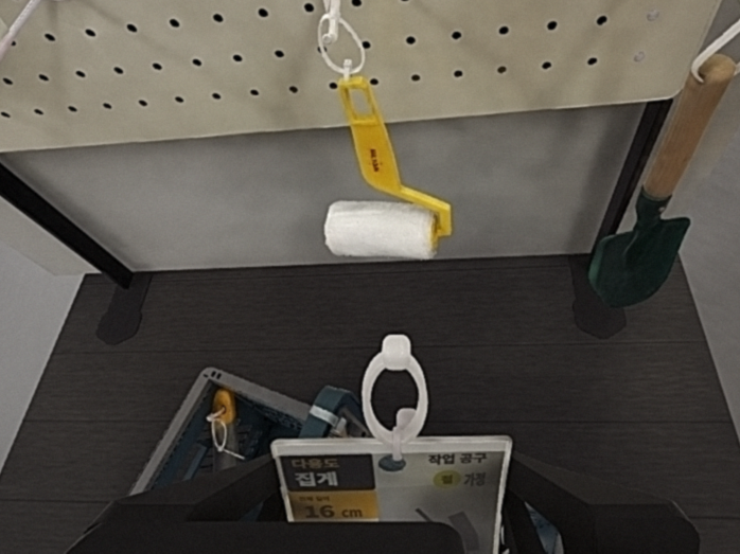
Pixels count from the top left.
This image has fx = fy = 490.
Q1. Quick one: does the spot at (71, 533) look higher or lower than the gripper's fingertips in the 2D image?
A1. lower

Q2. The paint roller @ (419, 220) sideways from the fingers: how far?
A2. right: 1.6 centimetres

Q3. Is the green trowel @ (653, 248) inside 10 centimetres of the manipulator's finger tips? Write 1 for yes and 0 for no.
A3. 0

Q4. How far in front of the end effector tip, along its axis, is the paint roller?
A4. 17.8 centimetres

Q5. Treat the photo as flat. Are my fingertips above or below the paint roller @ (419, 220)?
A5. below

